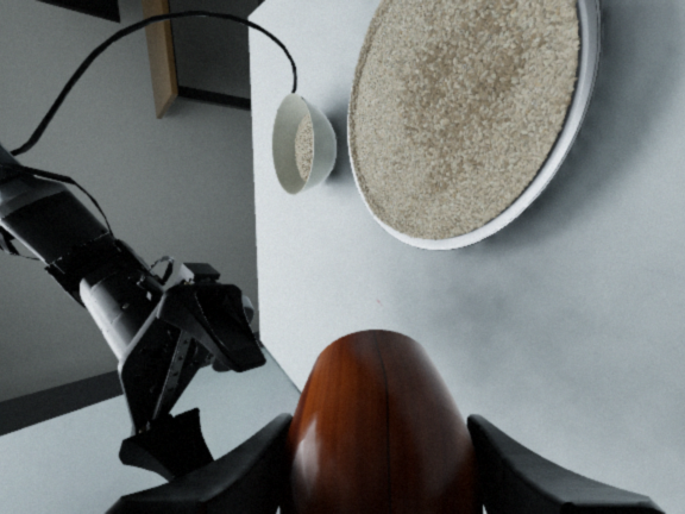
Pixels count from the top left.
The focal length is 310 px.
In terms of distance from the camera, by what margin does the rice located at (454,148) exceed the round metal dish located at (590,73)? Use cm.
7.1
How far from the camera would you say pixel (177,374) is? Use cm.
26.0
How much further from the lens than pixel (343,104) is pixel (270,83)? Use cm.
17.7
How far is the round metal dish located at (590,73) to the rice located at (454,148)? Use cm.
8.7
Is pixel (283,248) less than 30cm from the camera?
No
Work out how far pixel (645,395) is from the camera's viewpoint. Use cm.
17.3
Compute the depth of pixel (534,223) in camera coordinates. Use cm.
21.7
